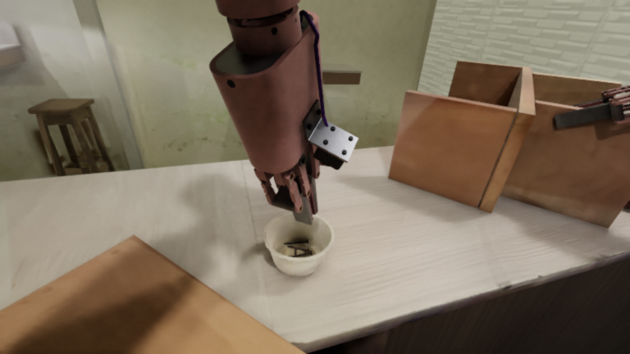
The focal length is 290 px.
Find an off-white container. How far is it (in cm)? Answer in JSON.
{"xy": [288, 233], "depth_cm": 41.1}
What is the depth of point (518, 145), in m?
0.435
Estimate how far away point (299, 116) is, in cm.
19.8
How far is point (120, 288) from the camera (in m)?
0.316
